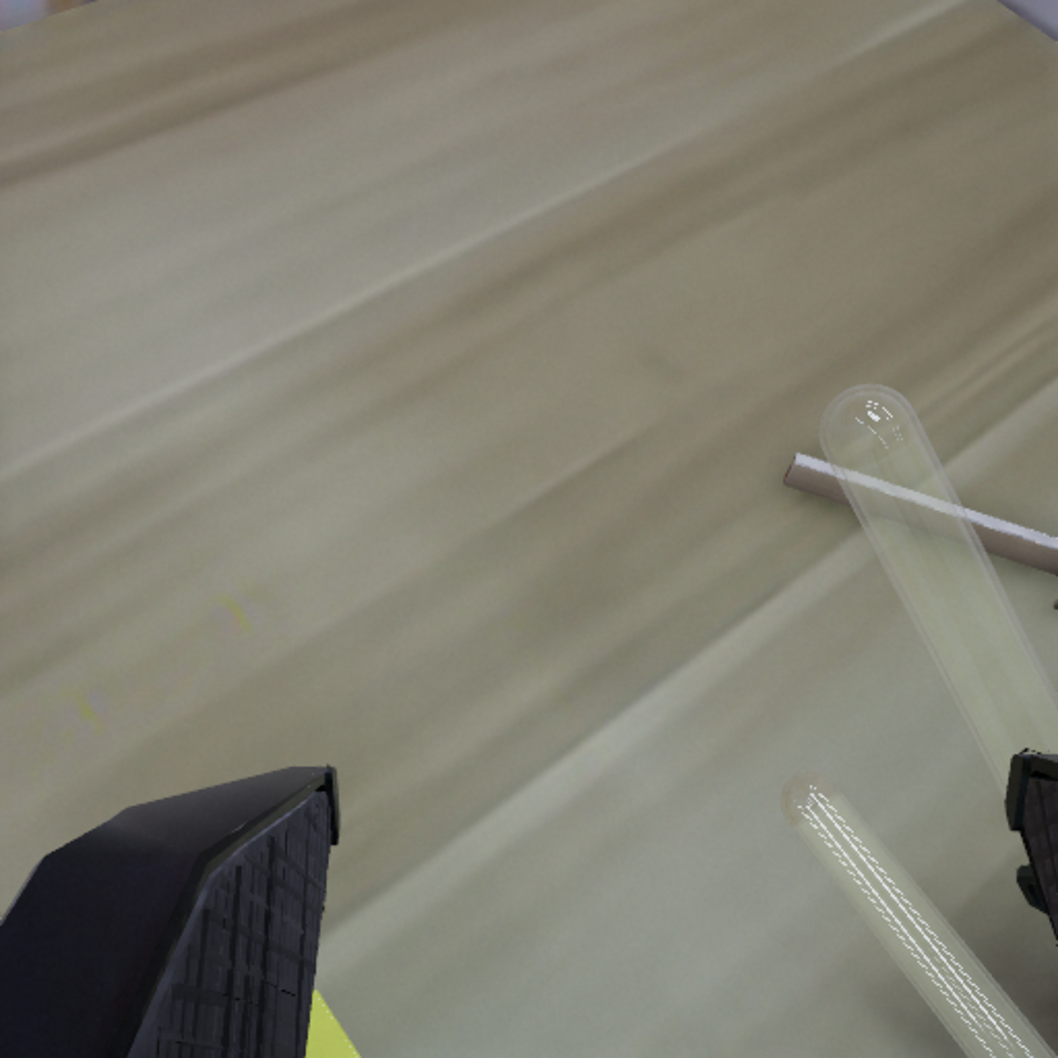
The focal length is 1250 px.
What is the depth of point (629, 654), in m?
0.30
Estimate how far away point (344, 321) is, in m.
0.35
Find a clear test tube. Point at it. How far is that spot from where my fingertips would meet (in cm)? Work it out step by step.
Where the fingertips would meet: pixel (699, 734), depth ≈ 8.3 cm
Clear test tube: pixel (945, 571), depth ≈ 17.5 cm
Ahead = object depth - fingertip depth = 17.5 - 8.3 = 9.2 cm
Right of the fingertips ≈ 4.7 cm
Down from the fingertips ≈ -0.8 cm
Straight-line distance = √(ahead² + right² + down²) = √(9.2² + 4.7² + (-0.8)²) = 10.4 cm
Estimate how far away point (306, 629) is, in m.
0.29
